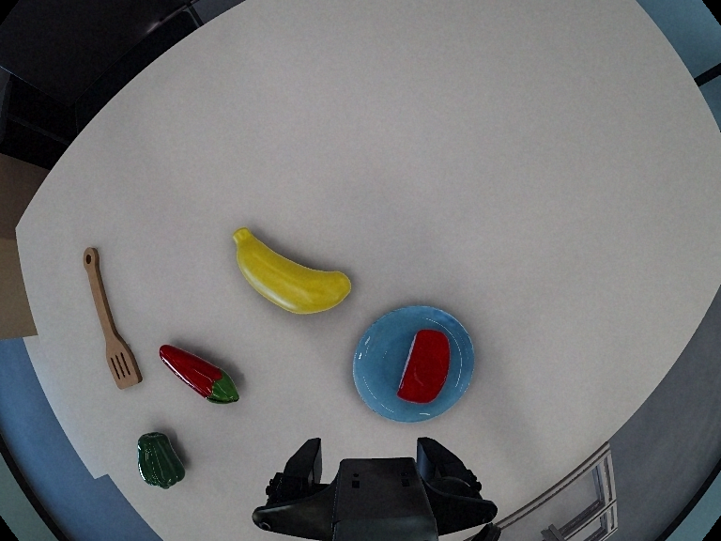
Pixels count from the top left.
TCP correction for pixel (305, 49): 5.8 centimeters left, 32.1 centimeters up
gripper-frame vertical shift to the yellow banana: 10.2 centimeters up
delta to the brown wooden spatula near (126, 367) (gripper frame): 23.0 centimeters left, 2.0 centimeters up, 6.0 centimeters forward
